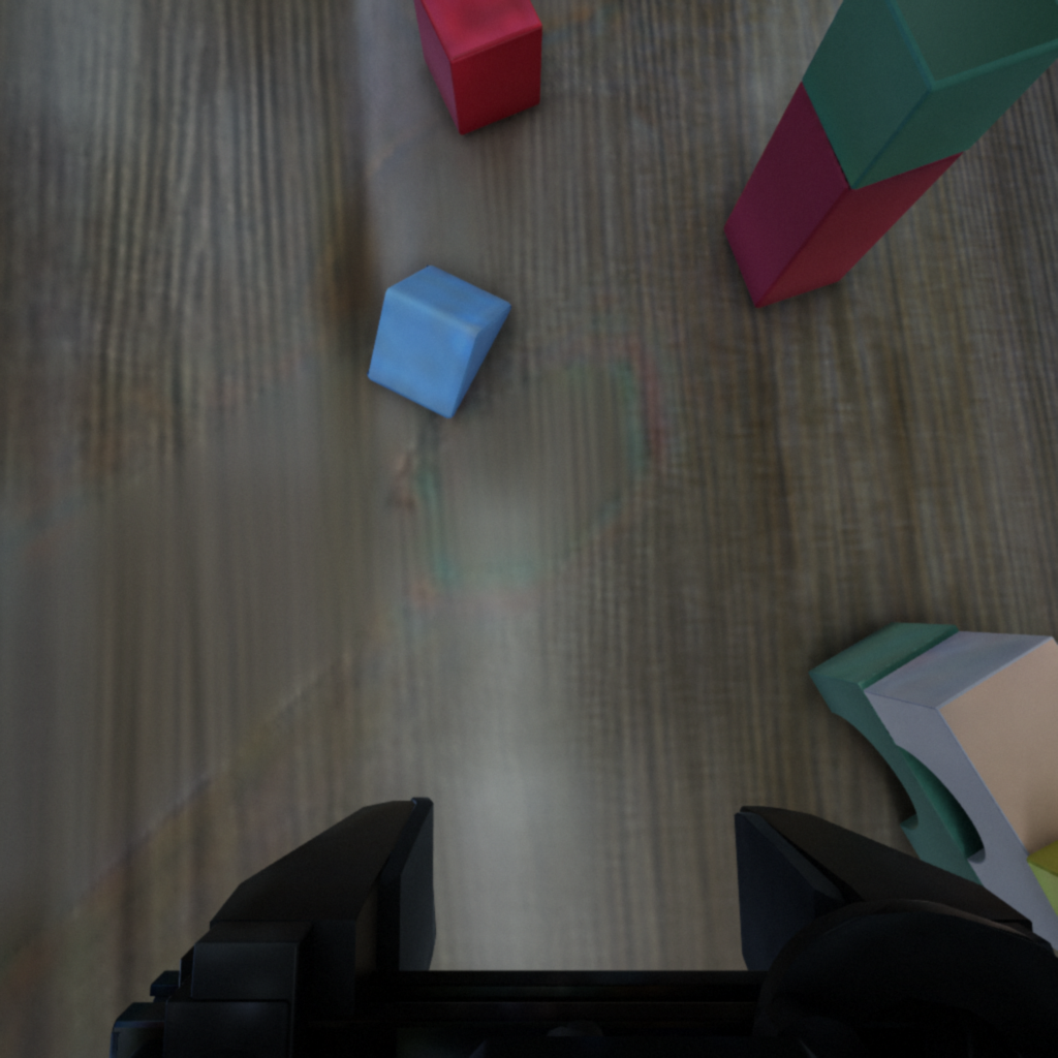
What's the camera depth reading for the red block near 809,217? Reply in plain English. The camera is 165 mm from the red block near 809,217.
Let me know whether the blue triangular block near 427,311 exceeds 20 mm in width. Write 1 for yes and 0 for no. 1
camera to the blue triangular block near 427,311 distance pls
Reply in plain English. That's 186 mm.
